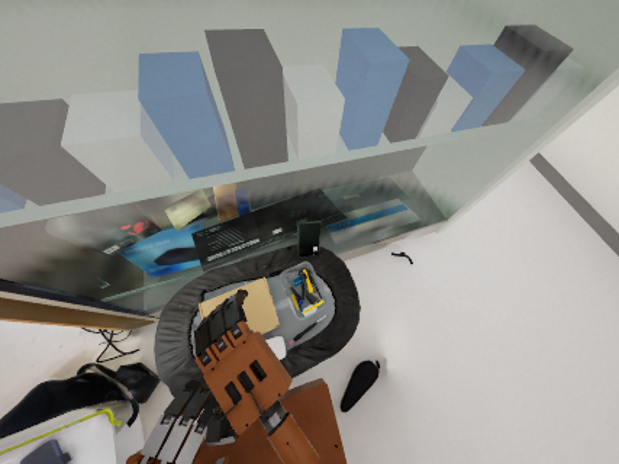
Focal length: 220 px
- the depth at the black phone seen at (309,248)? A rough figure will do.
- approx. 80cm
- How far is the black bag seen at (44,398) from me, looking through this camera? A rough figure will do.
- approx. 85cm
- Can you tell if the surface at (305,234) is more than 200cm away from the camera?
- no
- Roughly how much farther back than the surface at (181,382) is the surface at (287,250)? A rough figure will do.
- approx. 20cm
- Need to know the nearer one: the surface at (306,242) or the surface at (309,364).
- the surface at (309,364)
